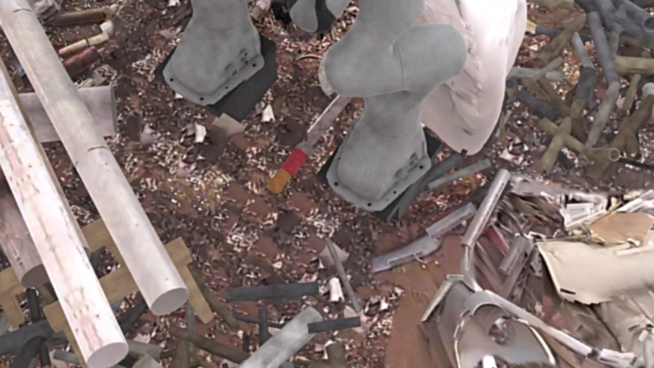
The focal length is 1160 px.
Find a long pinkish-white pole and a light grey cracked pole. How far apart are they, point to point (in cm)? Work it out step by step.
Long pinkish-white pole: pixel (49, 210), depth ~ 209.5 cm
Light grey cracked pole: pixel (108, 191), depth ~ 215.7 cm
Offset in the image plane ~ 9.8 cm
Depth offset = 215.7 - 209.5 = 6.2 cm
Distance = sqrt(offset in the image plane**2 + depth offset**2) = sqrt(9.8**2 + 6.2**2) = 11.6 cm
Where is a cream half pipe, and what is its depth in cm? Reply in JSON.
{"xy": [584, 258], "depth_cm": 229.5}
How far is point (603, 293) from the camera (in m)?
2.283
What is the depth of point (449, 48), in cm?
202.4
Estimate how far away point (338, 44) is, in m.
2.025
